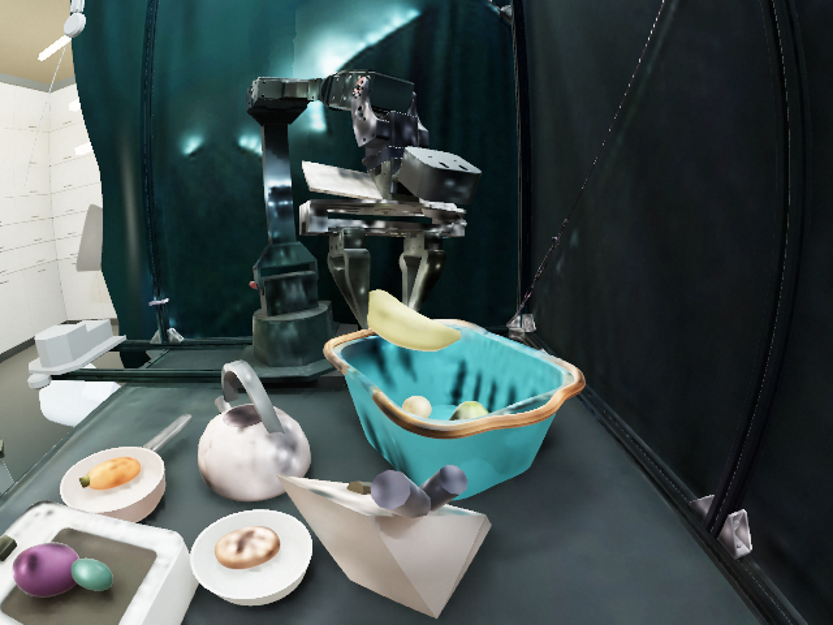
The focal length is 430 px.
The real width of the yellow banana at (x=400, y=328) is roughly 31 millimetres.
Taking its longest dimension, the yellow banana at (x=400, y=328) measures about 73 millimetres.
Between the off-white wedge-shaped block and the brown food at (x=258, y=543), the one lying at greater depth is the brown food.
